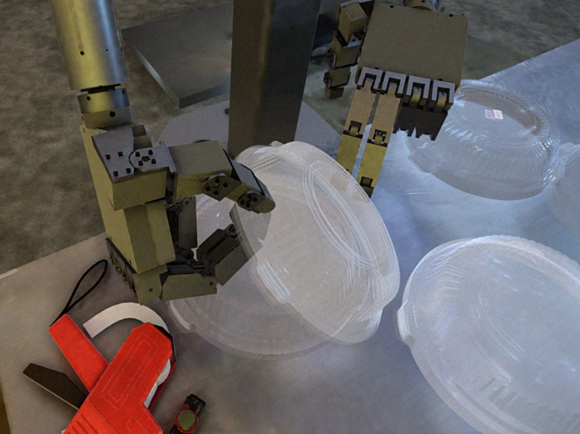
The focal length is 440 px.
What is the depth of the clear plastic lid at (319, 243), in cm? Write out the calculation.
Actual size: about 21.0 cm
Opposite edges: (287, 143), (352, 342)
Apparent size = sqrt((352 - 287)^2 + (342 - 143)^2) = 209 px
Depth = focal length * actual size / apparent size = 440 * 21.0 / 209 = 44.2 cm
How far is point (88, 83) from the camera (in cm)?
35.6
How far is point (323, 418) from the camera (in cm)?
43.9
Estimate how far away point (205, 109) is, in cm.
142.0
